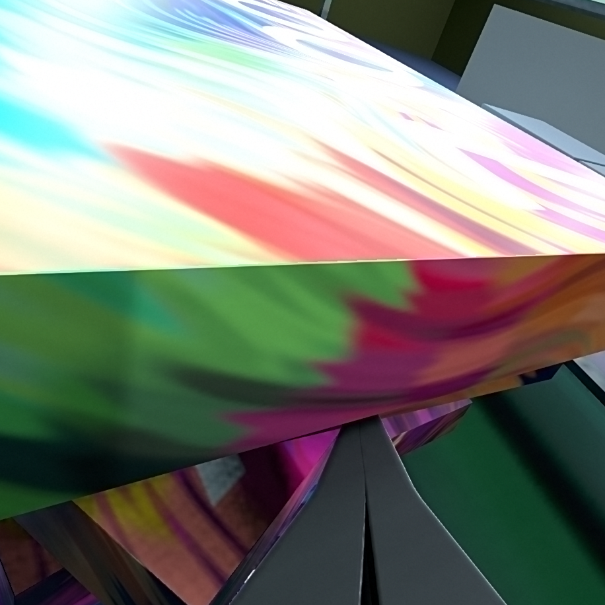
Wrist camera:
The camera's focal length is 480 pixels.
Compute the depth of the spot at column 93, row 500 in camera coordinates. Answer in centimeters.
13.9 cm
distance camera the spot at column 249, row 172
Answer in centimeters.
7.2 cm
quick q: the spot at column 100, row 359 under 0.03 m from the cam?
No
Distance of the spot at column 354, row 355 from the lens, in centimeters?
7.4 cm
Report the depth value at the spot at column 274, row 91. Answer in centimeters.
11.4 cm
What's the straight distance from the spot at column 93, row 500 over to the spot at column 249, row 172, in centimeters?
11.0 cm
